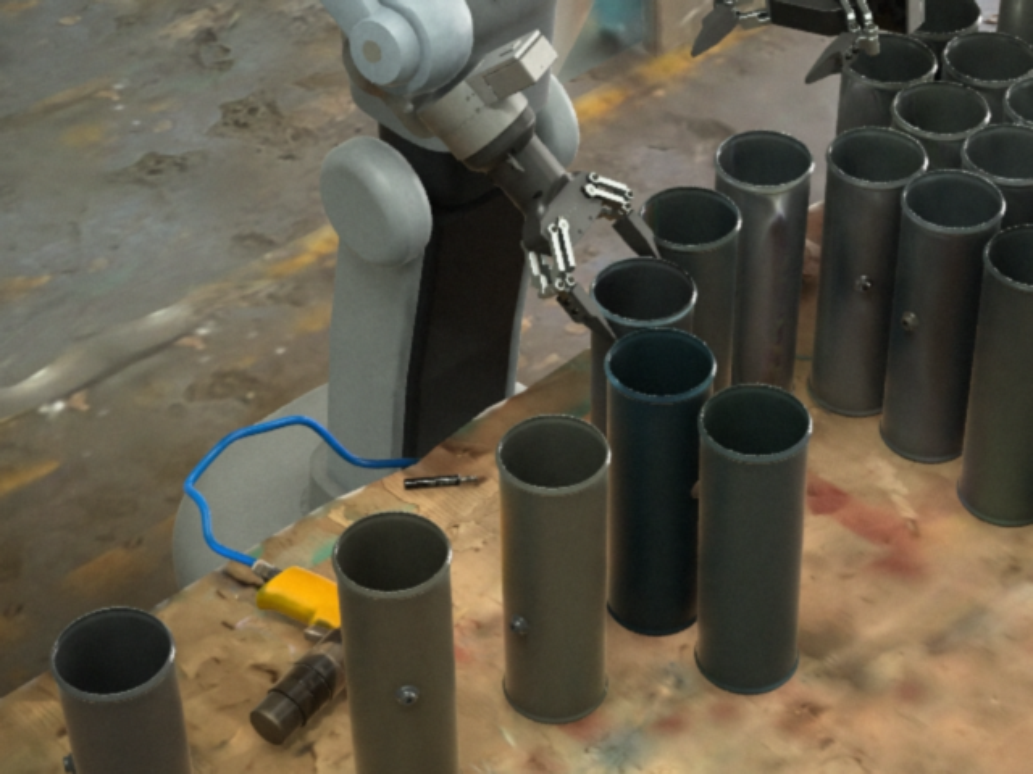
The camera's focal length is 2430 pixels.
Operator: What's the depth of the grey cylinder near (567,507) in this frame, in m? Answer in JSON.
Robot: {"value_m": 1.84}
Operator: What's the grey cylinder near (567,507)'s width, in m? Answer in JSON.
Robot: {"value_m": 0.08}
